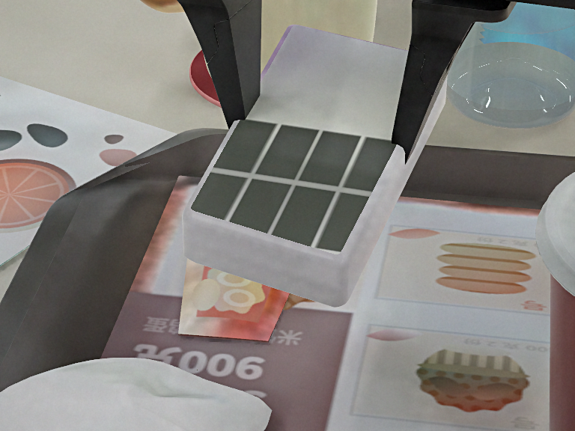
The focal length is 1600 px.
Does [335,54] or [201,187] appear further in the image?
[335,54]

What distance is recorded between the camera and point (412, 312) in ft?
2.030

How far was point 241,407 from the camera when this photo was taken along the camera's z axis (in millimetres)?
549

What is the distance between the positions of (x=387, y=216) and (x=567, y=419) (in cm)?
10.0

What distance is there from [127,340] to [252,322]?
1.88 inches

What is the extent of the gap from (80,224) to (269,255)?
17.1cm

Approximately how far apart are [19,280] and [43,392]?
0.090m

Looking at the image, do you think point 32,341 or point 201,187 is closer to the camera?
point 201,187

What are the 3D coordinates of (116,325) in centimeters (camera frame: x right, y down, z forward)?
(-6.6, 4.2, 61.5)

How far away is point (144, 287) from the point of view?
0.635 metres

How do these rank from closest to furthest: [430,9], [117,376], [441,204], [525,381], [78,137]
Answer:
[430,9] → [117,376] → [525,381] → [441,204] → [78,137]

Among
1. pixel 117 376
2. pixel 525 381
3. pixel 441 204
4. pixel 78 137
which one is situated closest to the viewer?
pixel 117 376

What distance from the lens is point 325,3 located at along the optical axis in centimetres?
72.1

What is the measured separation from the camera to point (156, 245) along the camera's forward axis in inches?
25.99

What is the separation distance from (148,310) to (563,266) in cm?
22.9

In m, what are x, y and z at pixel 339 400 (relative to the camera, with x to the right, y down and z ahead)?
(0.019, 0.067, 0.575)

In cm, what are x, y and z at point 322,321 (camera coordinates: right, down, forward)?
(1.3, 4.1, 61.5)

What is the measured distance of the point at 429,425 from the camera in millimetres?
563

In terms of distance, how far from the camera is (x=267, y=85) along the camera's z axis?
0.574 meters

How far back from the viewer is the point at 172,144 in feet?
2.288

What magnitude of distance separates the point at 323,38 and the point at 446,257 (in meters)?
0.109

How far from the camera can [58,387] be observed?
1.744 ft

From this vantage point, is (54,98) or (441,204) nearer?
(441,204)
